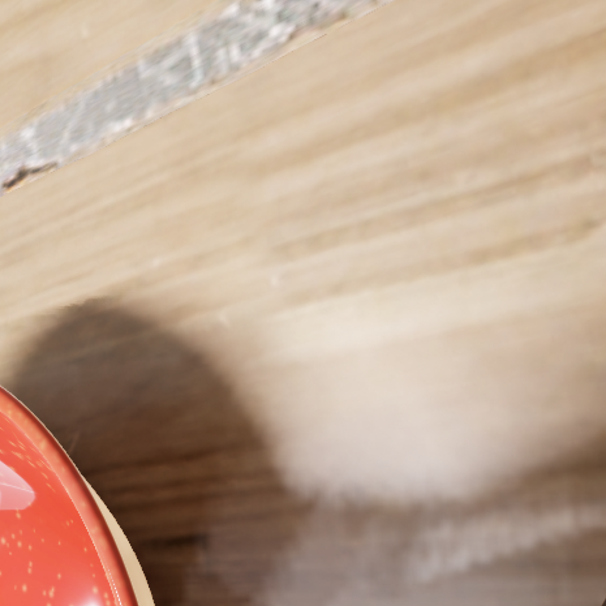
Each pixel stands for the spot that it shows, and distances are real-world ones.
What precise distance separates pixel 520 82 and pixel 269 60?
0.06 metres

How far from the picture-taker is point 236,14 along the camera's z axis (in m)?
0.20

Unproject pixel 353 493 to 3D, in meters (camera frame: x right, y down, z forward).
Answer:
(0.012, 0.046, 0.170)

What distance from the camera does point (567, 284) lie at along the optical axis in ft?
0.50

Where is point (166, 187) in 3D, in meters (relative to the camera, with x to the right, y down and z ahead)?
(-0.039, -0.032, 0.205)

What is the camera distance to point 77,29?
0.746 feet

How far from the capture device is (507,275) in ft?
0.52

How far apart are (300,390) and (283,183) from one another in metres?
0.05

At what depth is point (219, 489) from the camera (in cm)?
18.8

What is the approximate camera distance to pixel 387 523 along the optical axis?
16.5cm

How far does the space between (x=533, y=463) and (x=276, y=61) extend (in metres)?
0.12

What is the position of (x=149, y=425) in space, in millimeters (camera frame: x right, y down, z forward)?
(-44, 35, 201)

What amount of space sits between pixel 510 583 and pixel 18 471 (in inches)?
5.35

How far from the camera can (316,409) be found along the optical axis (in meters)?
0.18

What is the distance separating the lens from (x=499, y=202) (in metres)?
0.16

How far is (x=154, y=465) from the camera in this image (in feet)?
0.65
